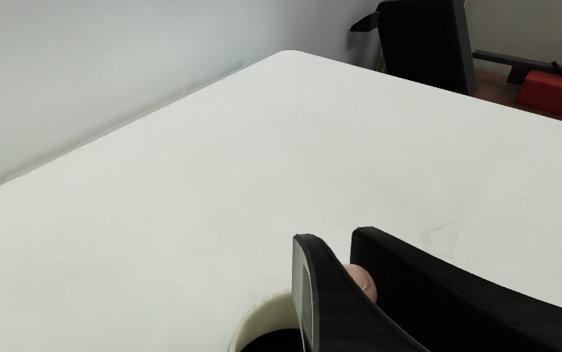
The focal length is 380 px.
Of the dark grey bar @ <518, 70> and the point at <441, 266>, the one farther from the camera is the dark grey bar @ <518, 70>.
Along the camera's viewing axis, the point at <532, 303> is 8.2 centimetres out.
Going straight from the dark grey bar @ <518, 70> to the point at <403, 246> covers 106.3 centimetres.
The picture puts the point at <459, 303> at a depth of 8.2 centimetres.
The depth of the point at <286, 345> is 21.5 centimetres.
